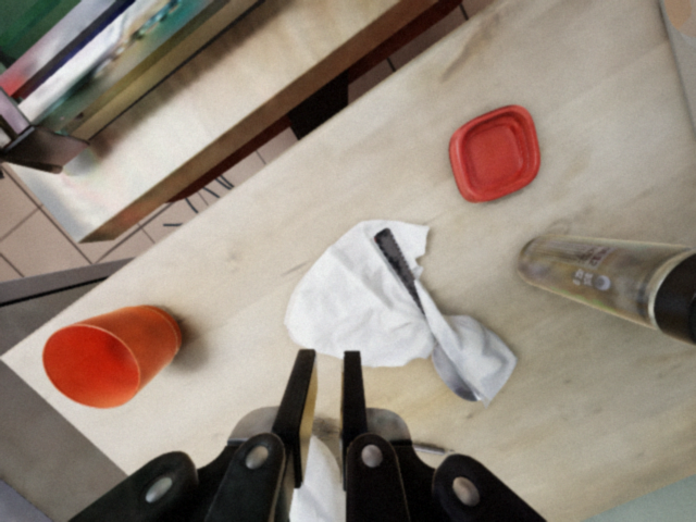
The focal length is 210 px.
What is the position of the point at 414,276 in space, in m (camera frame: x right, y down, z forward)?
(0.061, 0.014, 0.197)

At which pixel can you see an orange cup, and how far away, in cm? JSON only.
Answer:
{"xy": [102, 377], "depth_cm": 19.0}

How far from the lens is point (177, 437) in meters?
0.24

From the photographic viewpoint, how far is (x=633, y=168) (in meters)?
0.18

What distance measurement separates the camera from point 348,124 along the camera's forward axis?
0.17 meters

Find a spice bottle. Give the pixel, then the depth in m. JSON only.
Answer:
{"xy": [613, 270], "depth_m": 0.125}

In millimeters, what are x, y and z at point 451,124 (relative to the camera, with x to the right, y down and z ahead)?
(85, -112, 175)

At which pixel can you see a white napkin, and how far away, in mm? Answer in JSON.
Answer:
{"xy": [338, 302], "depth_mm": 196}

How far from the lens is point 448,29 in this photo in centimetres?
91.4

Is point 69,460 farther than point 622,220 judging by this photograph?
Yes

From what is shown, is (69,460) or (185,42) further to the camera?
(69,460)

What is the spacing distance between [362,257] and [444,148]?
11.4 centimetres

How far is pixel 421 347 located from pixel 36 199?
73.17 inches

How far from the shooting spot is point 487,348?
0.20 metres

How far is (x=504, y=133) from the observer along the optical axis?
173 millimetres

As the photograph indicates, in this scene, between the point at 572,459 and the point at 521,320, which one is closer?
the point at 521,320

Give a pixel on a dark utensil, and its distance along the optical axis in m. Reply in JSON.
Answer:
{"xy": [405, 274], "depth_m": 0.192}

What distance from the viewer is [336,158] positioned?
18.1cm

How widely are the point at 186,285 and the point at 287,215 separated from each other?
119 mm

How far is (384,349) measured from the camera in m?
0.20

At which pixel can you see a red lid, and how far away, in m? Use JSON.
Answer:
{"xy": [488, 147], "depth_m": 0.175}

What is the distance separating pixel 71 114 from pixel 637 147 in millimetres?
485
